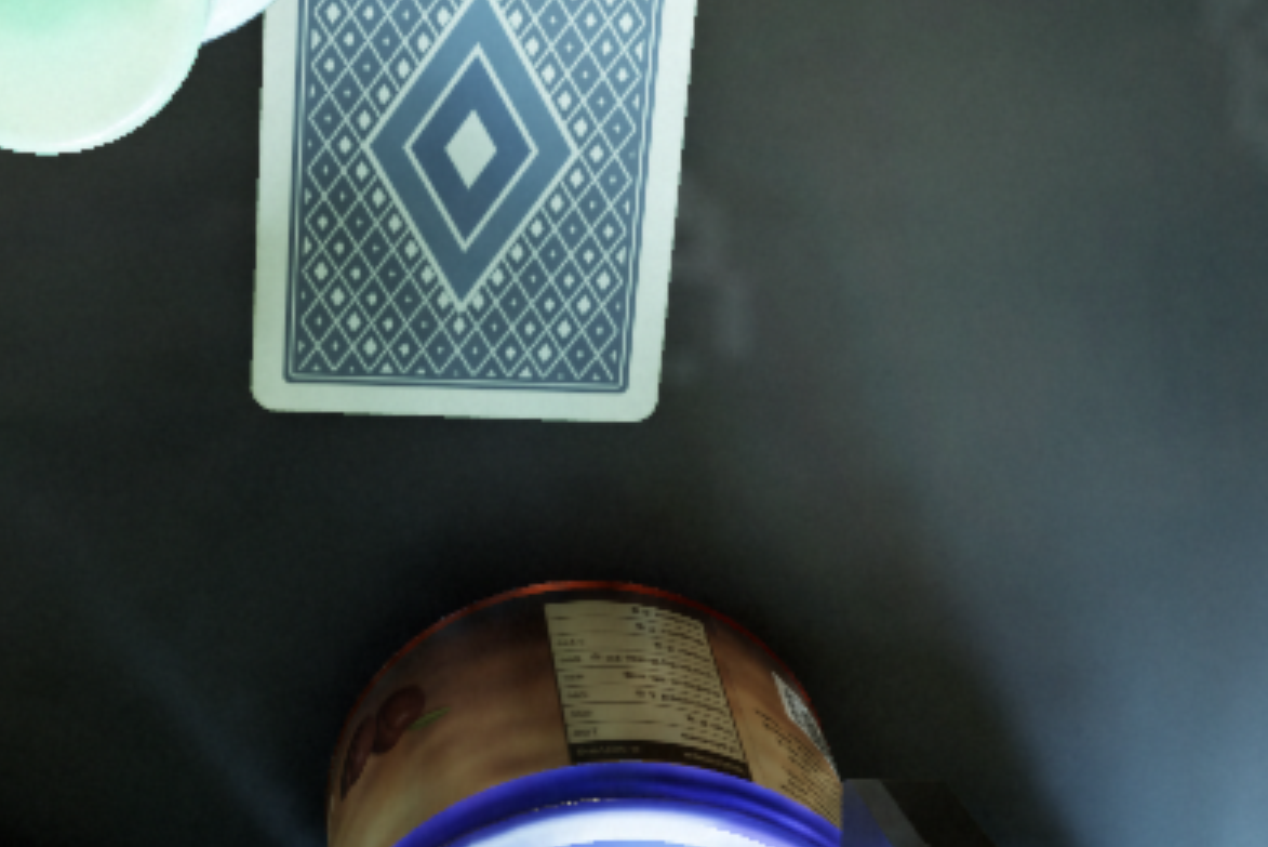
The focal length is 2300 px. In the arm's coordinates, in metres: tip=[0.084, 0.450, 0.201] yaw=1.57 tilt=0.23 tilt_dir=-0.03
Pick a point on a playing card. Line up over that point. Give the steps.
Playing card: at (510, 37)
Going straight down, the gripper lands at: (298, 167)
Error right in the image ≈ 0.031 m
Error up in the image ≈ 0.020 m
Image right, in the arm's axes = (cos(yaw), sin(yaw)) = (cos(1.57), sin(1.57)) = (0.001, 1.000)
Image up, in the arm's axes = (-sin(yaw), cos(yaw)) = (-1.000, 0.001)
Move = error right × image right + error up × image up = 0.031 × (0.001, 1.000) + 0.020 × (-1.000, 0.001) = (-0.020, 0.031) m
Target = tip + move = (0.084, 0.450) + (-0.020, 0.031) = (0.064, 0.481) m
Length of the move = √((-0.020)² + 0.031²) = 0.037 m
Already lined up (within 0.02 m)? 0.037 ≥ 0.02, so no
